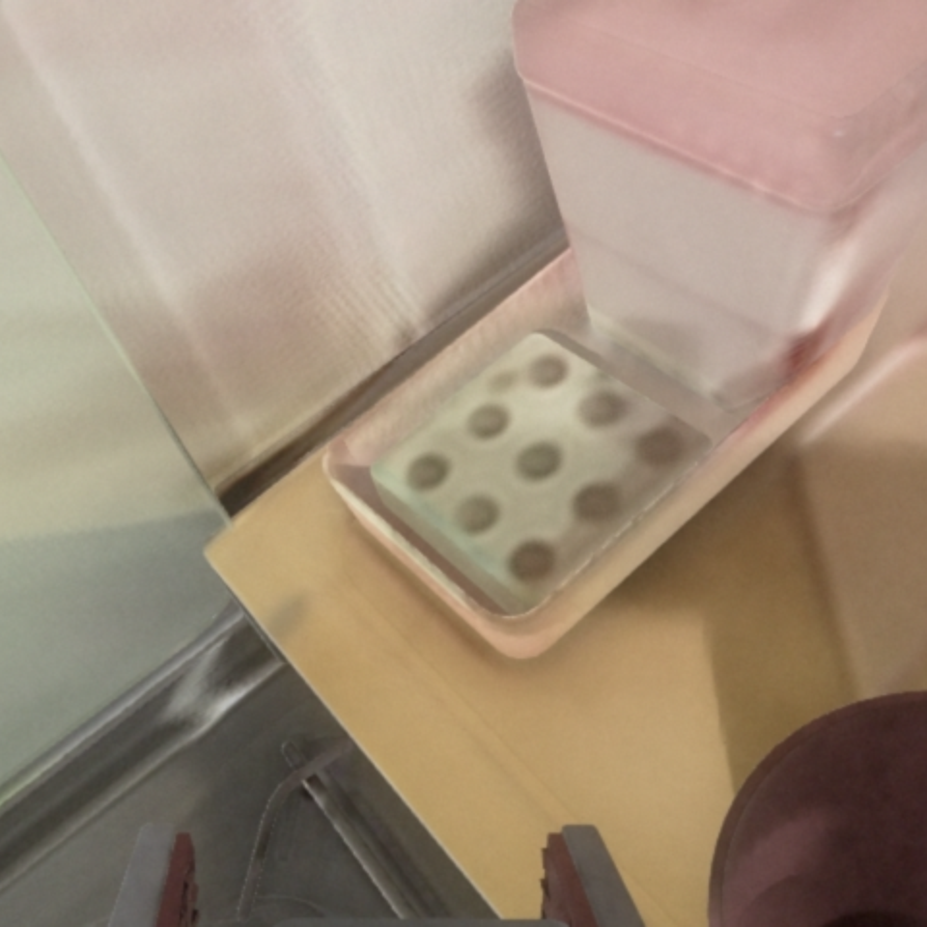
Input: Determine the left-right offset of point (528, 2) from the fingertips. Give it in inches. No need to be exact. Tell me briefly.
Output: Best guess: 2 inches to the right.
Input: In the tool frame, what is the left/right and up/down move toward point (825, 406)? Give it in inches. No need to be exact. Answer in a sentence.
Output: The move is 7 inches to the right and 1 inch up.
Input: For the pink soap dispenser located at (790, 298), what's the left/right correction for the gripper? Give it in inches. No need to be exact. Tell me briefly.
Output: It comes to 5 inches to the right.
Input: Tell me how far the end effector's fingertips are from the pan support. Give it in inches. No need to be exact. Tell me briefly.
Output: It measures 10 inches.
